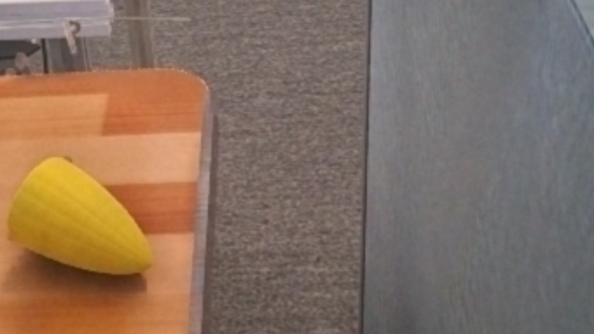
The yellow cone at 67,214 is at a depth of 1.3 feet.
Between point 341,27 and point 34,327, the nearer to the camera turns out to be point 34,327.
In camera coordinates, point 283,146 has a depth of 4.5 feet.
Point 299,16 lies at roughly 5.2 feet from the camera.
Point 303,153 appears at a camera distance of 4.4 feet.
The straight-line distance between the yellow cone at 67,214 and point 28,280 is 0.1 feet.
